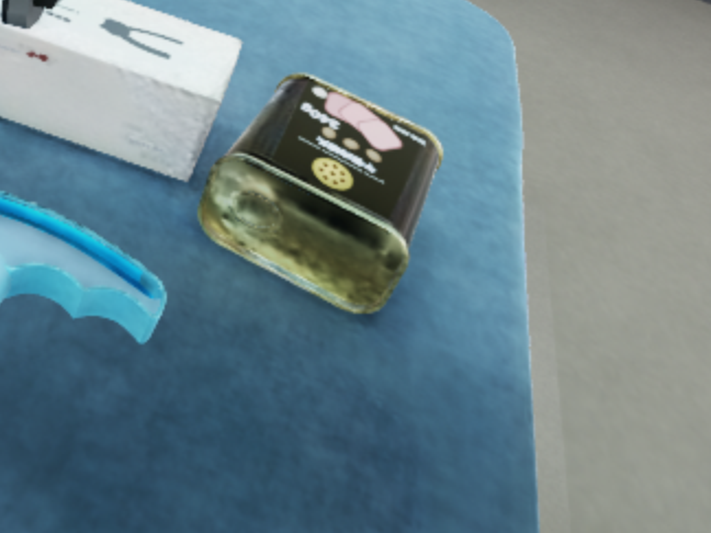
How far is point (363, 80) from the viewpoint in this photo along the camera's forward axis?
500 mm

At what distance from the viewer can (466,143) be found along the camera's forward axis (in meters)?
0.489

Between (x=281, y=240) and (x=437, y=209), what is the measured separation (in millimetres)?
121

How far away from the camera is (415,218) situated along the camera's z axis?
13.40 inches

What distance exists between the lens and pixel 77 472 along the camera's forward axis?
0.255 metres

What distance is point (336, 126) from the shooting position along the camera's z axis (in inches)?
14.02

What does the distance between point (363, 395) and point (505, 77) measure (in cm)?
33.9

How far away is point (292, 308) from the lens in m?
0.340

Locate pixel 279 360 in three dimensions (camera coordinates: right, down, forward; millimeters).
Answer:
(-33, 37, 318)

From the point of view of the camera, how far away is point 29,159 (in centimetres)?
33.6

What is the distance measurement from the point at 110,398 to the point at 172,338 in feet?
0.121

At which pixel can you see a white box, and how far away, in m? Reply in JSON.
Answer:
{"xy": [86, 53], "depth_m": 0.318}

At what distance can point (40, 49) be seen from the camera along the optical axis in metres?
0.317

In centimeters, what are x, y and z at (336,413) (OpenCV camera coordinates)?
(-1.0, 5.5, 31.3)

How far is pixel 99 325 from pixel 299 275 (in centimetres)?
9.6
